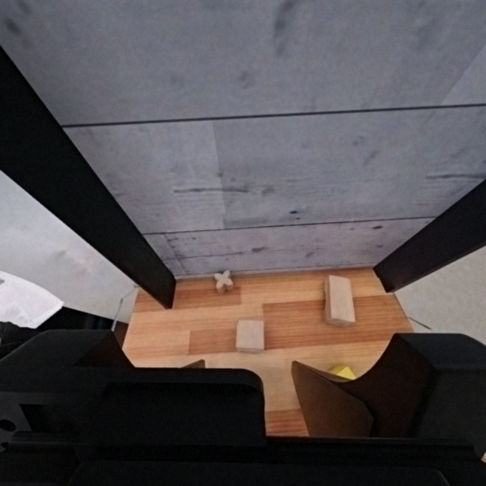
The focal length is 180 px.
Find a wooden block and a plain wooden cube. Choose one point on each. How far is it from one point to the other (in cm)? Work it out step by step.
Wooden block: at (342, 305), depth ~ 23.7 cm
Plain wooden cube: at (247, 331), depth ~ 19.6 cm
Offset across the image ~ 12.6 cm
Depth offset = 23.7 - 19.6 = 4.1 cm
Total distance = sqrt(offset across the image**2 + depth offset**2) = sqrt(12.6**2 + 4.1**2) = 13.3 cm
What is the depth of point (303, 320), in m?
0.26
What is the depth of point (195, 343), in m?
0.24
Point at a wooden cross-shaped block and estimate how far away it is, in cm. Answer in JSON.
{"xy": [224, 284], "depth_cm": 26.7}
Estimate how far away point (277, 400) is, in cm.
20.8
